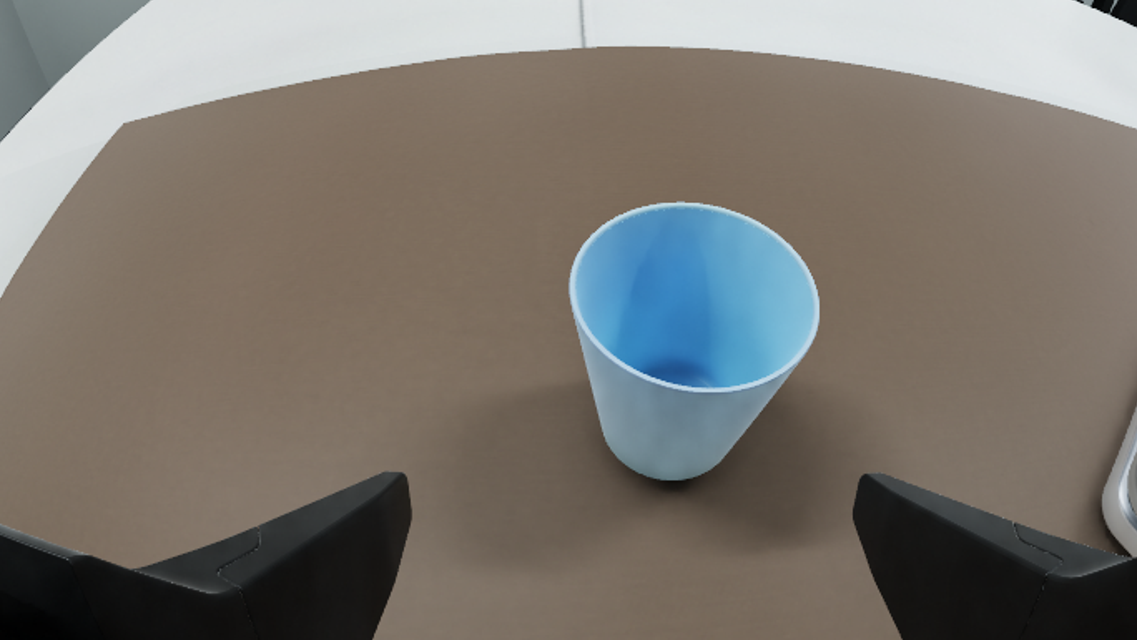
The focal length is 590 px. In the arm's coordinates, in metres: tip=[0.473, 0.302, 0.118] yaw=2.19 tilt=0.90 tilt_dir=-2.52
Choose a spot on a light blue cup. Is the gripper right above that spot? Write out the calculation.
Light blue cup: at (659, 366)
Where the gripper would land: (616, 614)
Offset right in the image ~ 0.019 m
Offset up in the image ~ 0.102 m
Image right, in the arm's axes = (cos(yaw), sin(yaw)) = (cos(2.19), sin(2.19)) = (-0.580, 0.814)
Image up, in the arm's axes = (-sin(yaw), cos(yaw)) = (-0.814, -0.580)
Move = offset right * image right + offset up * image up = 0.019 * (-0.580, 0.814) + 0.102 * (-0.814, -0.580) = (-0.094, -0.044) m
Goal = tip + move = (0.473, 0.302) + (-0.094, -0.044) = (0.379, 0.258) m
Distance to move = sqrt((-0.094)**2 + (-0.044)**2) = 0.104 m
Lined up (within 0.02 m)? 0.104 >= 0.02, so no
